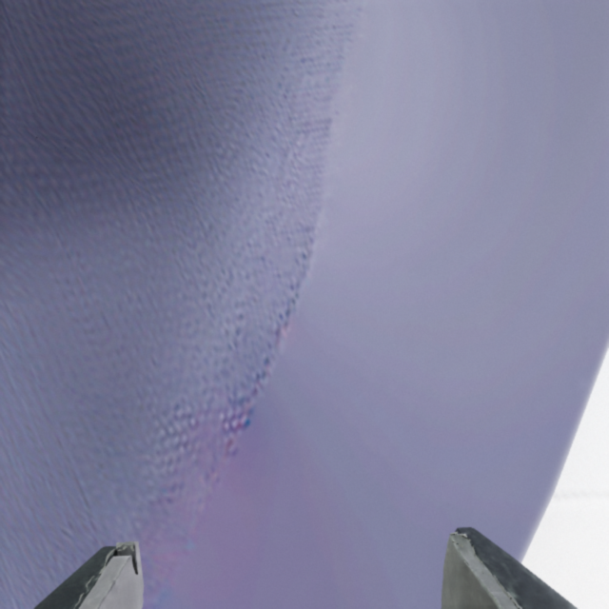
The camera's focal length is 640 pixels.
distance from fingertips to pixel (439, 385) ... 99 mm
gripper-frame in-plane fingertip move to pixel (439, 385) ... 44 mm to the right, 19 mm down
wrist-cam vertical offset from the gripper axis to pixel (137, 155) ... 44 mm up
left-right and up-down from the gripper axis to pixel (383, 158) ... 30 mm to the right, 40 mm up
